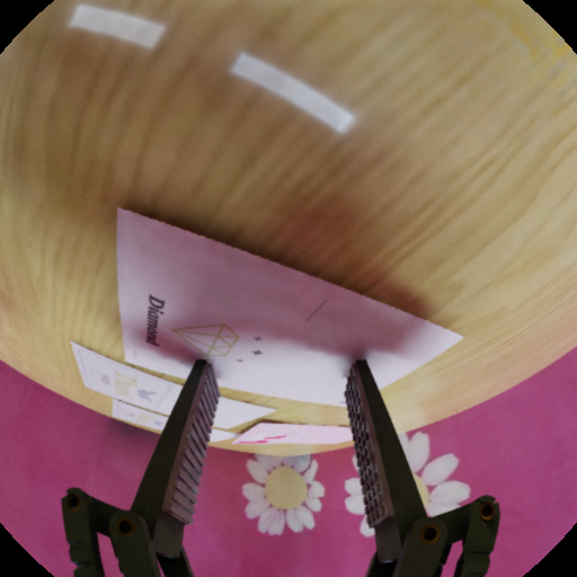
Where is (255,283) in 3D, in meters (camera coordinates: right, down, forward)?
(-0.009, -0.001, 0.071)

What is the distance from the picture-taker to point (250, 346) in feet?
0.320

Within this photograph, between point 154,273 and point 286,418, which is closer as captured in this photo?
point 154,273

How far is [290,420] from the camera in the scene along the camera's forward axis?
191 millimetres

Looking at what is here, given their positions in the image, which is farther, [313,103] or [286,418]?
[286,418]

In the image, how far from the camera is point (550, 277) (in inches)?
2.81

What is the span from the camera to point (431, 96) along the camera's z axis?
3.5 cm

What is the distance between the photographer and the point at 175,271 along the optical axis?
6.7 centimetres

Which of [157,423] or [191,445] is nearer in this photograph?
[191,445]

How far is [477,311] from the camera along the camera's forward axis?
0.284ft

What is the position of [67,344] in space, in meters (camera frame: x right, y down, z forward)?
(-0.133, 0.034, 0.111)

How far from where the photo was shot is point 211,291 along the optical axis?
0.239 feet

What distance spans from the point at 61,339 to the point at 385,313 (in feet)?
0.562

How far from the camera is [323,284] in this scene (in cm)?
7.1

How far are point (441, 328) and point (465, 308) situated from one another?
0.014 m

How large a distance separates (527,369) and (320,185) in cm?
26.2

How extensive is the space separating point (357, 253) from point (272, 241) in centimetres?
2.3
